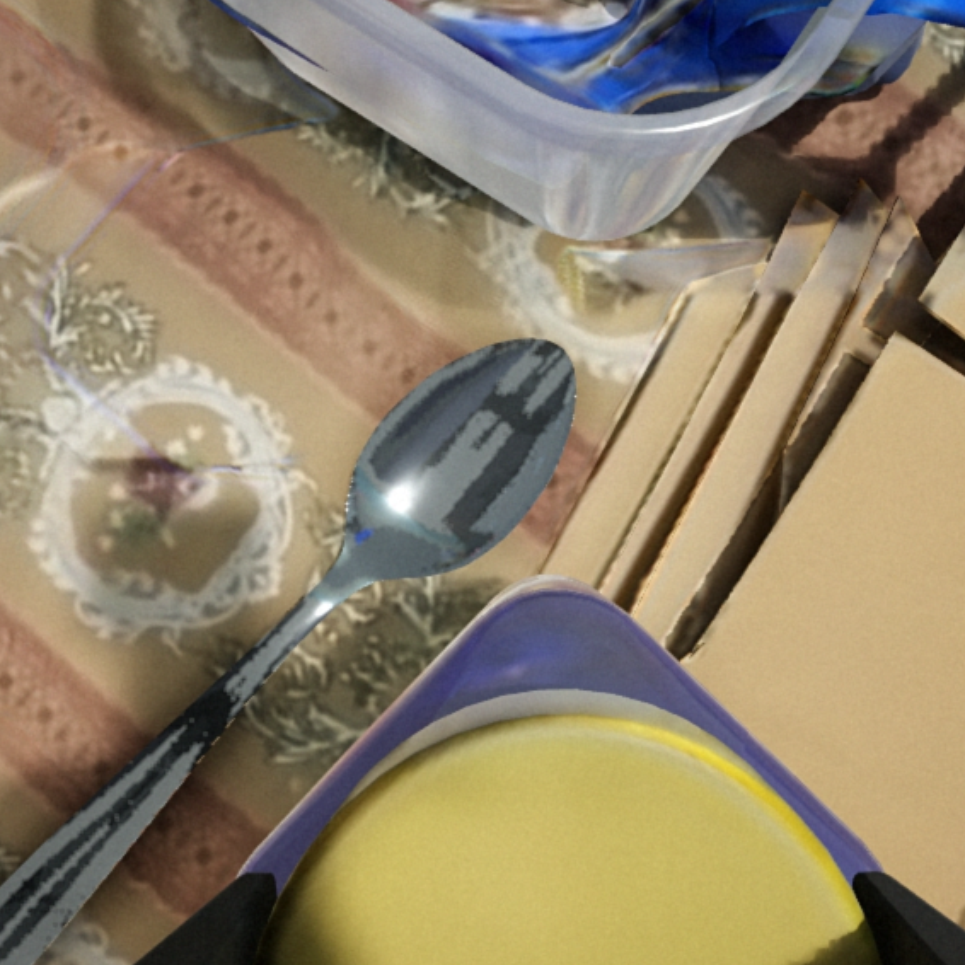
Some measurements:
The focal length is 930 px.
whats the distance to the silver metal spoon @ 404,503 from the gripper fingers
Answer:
13 centimeters.
